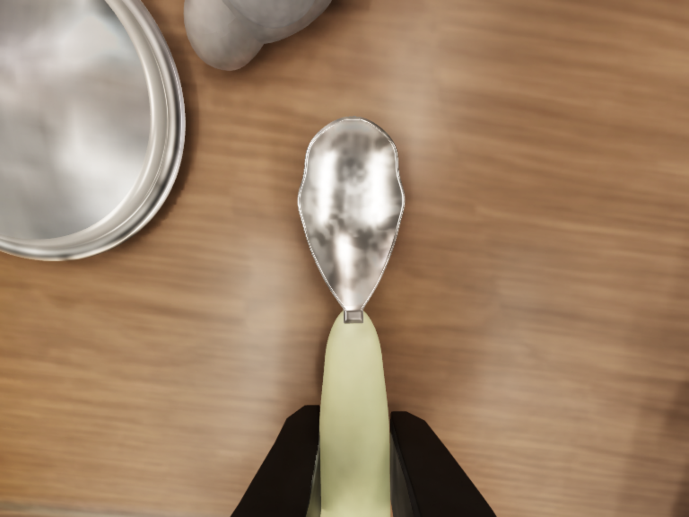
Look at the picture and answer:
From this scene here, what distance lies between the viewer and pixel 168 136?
7.1 centimetres

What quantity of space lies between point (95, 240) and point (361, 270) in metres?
0.091

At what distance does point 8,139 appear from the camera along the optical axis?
63 mm

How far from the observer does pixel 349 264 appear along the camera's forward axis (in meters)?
0.068

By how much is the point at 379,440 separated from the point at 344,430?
11 millimetres

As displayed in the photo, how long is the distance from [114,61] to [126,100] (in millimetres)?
11

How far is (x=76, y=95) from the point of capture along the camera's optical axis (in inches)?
2.48

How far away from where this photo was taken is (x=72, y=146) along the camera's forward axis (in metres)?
0.065

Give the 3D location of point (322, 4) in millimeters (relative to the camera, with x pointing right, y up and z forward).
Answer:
(-6, 72, 63)

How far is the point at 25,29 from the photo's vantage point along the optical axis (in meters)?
0.060

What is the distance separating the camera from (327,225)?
6.8cm

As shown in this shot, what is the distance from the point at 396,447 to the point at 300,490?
2.7cm

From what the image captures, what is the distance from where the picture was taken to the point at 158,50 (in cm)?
6.8

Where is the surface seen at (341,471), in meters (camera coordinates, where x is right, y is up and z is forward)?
(-0.001, -0.060, 0.062)
